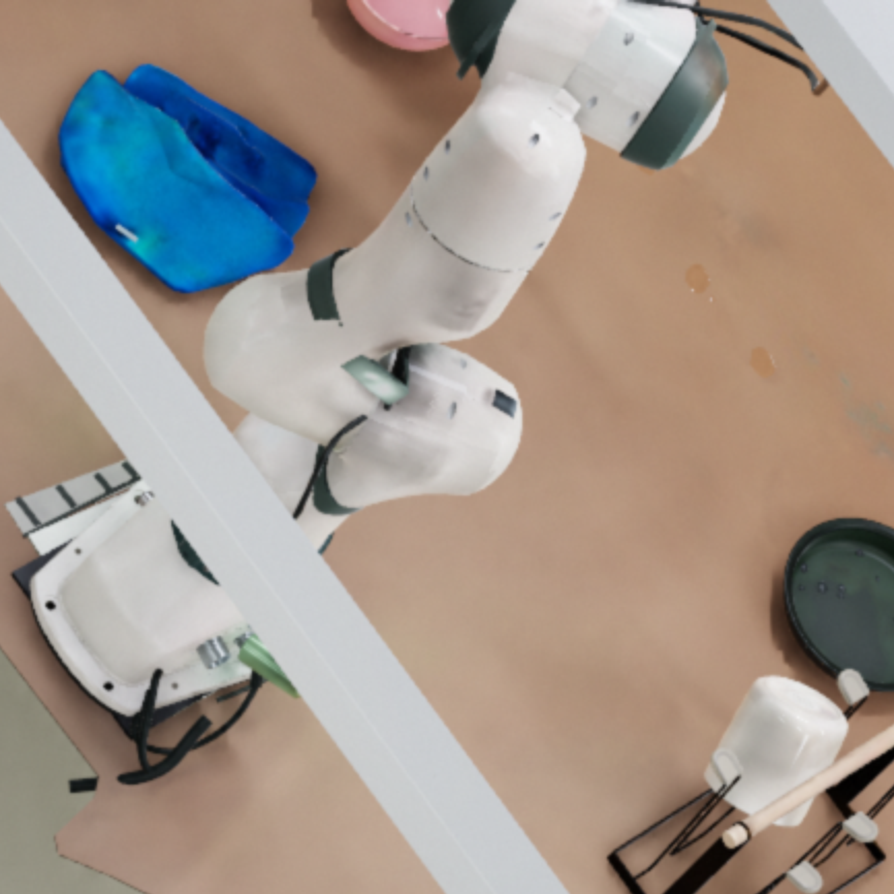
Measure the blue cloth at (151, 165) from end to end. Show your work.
Real size: about 22.1 cm
Edge pixels: (68, 110), (288, 257)
Size in pixels = sqrt((288 - 68)^2 + (257 - 110)^2) = 265 px
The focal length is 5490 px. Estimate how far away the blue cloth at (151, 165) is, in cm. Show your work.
Distance from the camera = focal length * real size / size in pixels = 5490 * 22.1 / 265 = 457.8 cm
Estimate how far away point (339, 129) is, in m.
4.722
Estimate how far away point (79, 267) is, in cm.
302.9
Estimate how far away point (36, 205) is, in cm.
303.5
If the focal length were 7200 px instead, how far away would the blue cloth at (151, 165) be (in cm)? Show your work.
Distance from the camera = focal length * real size / size in pixels = 7200 * 22.1 / 265 = 600.5 cm
